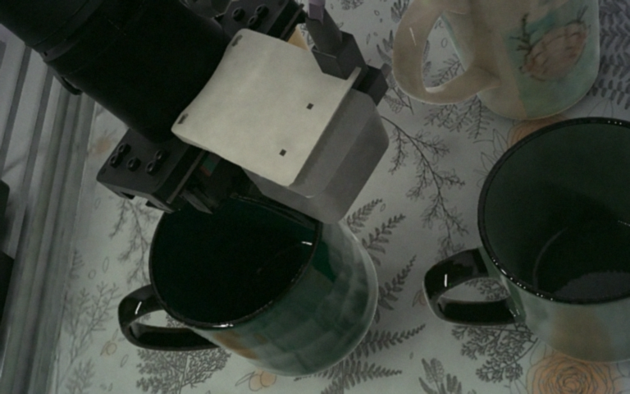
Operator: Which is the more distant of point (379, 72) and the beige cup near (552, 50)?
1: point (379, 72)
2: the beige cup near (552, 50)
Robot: 2
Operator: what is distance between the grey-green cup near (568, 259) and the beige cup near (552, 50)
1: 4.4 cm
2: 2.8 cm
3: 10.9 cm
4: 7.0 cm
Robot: 3
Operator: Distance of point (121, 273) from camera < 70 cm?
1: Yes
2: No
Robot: 1
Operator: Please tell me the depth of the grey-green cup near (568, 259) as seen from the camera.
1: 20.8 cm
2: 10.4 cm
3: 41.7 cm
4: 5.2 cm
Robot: 3
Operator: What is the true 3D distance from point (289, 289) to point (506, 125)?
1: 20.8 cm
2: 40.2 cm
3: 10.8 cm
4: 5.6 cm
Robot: 1
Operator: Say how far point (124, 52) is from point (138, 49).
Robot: 0.5 cm
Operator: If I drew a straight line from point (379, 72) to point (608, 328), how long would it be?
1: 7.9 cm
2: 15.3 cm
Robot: 2
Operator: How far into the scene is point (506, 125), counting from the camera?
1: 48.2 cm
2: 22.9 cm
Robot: 1
